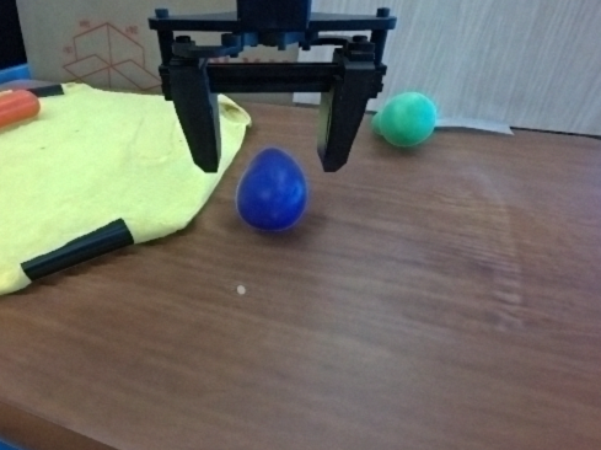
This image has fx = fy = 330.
1. Depth to the blue egg, please.
1. 30 cm
2. 16 cm
2
2. depth from camera for the green toy
1. 25 cm
2. 38 cm
3. 11 cm
4. 16 cm
1
3. Is the blue egg more than 2 cm wide, edge to edge?
1. No
2. Yes
2
